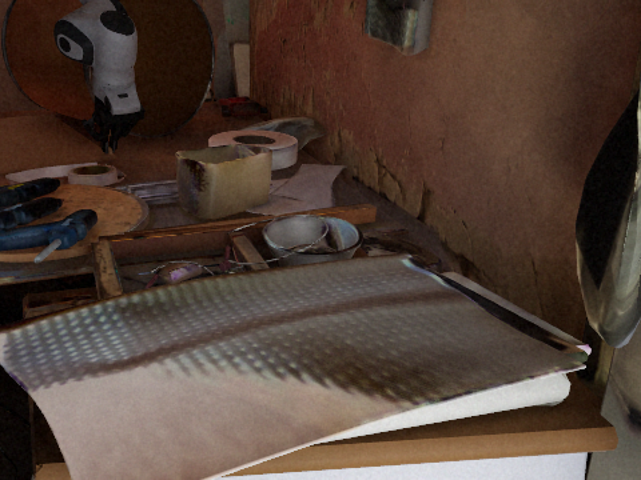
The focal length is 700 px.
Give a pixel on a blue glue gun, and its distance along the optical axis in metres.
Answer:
(19, 239), 1.065 metres

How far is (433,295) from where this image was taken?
2.761ft

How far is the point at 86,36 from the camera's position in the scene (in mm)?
1400

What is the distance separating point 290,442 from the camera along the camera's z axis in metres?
0.57

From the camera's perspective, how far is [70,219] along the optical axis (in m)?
1.11

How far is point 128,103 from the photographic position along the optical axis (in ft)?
4.80

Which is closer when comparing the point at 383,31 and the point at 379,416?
the point at 379,416

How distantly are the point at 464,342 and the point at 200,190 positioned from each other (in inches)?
26.18

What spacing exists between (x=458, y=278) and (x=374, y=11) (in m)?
0.58

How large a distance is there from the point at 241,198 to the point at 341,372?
27.22 inches

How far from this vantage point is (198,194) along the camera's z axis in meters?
1.26

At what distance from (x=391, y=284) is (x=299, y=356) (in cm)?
22.8

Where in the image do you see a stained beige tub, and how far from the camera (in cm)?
[247, 178], 129.5 cm

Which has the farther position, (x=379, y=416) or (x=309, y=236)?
(x=309, y=236)

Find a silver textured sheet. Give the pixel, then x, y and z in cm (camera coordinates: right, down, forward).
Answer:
(269,367), at (-4.8, 12.0, 65.8)

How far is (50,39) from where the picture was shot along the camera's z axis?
1.72m

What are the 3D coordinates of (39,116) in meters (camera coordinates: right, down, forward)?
(-0.820, -0.361, 2.001)

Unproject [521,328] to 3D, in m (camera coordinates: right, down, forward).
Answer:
(0.224, 0.099, 0.797)

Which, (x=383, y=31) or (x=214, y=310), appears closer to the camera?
(x=214, y=310)

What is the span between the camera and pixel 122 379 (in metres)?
0.63
